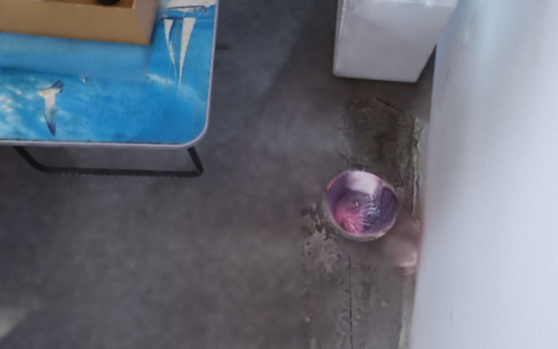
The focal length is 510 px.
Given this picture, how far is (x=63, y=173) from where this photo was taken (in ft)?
4.269

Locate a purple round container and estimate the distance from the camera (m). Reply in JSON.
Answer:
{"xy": [346, 201], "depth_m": 1.289}

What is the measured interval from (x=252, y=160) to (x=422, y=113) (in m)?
0.477

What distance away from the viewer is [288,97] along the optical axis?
139.0 cm

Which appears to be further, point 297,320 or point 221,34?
point 221,34

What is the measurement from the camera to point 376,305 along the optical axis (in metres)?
1.214

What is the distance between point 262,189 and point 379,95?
0.417m

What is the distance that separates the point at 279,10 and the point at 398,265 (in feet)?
2.609

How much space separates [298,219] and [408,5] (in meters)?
0.561

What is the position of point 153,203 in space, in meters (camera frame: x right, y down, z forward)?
(-0.317, 0.074, 1.290)

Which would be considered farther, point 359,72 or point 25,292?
point 359,72

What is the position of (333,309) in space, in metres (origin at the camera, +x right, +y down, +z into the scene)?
(0.130, 0.321, 1.211)

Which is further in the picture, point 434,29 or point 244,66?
point 244,66

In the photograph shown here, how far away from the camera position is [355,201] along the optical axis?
1290 millimetres

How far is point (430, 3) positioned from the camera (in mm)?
1093

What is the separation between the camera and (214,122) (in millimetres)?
1364

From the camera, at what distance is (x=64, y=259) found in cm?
124.3

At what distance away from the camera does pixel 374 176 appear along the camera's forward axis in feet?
4.058
